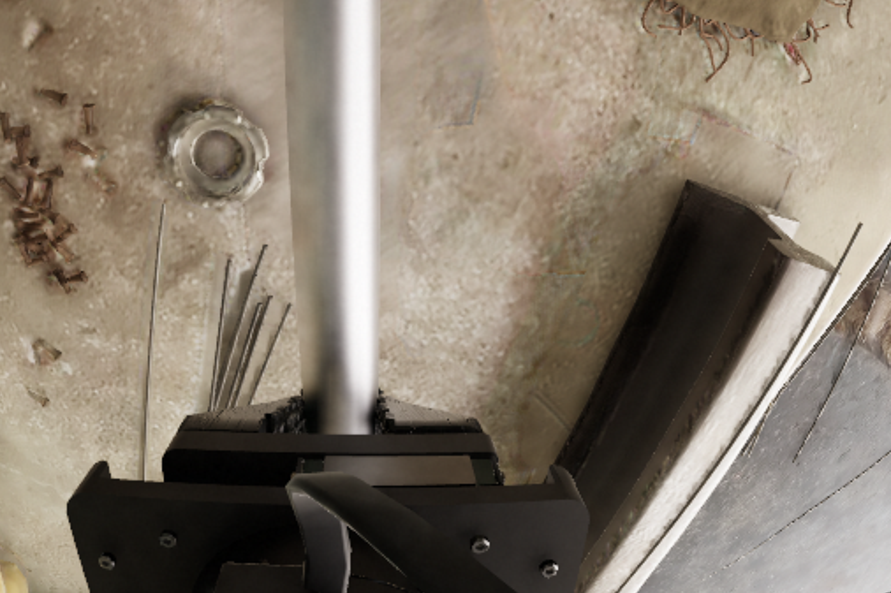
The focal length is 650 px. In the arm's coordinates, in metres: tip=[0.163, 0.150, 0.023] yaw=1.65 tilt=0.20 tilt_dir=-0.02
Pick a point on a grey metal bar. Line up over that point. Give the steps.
Grey metal bar: pixel (754, 296)
Going straight down, the gripper lands at: (351, 320)
Gap right in the image ≈ 0.151 m
Gap up in the image ≈ 0.038 m
Image right, in the arm's axes = (cos(yaw), sin(yaw)) = (cos(1.65), sin(1.65)) = (-0.079, 0.997)
Image up, in the arm's axes = (-sin(yaw), cos(yaw)) = (-0.997, -0.079)
Move = gap right × image right + gap up × image up = 0.151 × (-0.079, 0.997) + 0.038 × (-0.997, -0.079) = (-0.050, 0.148) m
Target = tip + move = (0.163, 0.150) + (-0.050, 0.148) = (0.113, 0.298) m
Length of the move = √((-0.050)² + 0.148²) = 0.156 m
Lined up before moving (within 0.02 m)? 0.156 ≥ 0.02, so no
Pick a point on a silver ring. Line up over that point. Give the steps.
Silver ring: pixel (191, 129)
Going straight down, the gripper lands at: (351, 320)
Gap right in the image ≈ -0.057 m
Gap up in the image ≈ 0.085 m
Image right, in the arm's axes = (cos(yaw), sin(yaw)) = (cos(1.65), sin(1.65)) = (-0.079, 0.997)
Image up, in the arm's axes = (-sin(yaw), cos(yaw)) = (-0.997, -0.079)
Move = gap right × image right + gap up × image up = -0.057 × (-0.079, 0.997) + 0.085 × (-0.997, -0.079) = (-0.080, -0.064) m
Target = tip + move = (0.163, 0.150) + (-0.080, -0.064) = (0.083, 0.086) m
Length of the move = √((-0.080)² + (-0.064)²) = 0.102 m
Lined up before moving (within 0.02 m)? 0.102 ≥ 0.02, so no
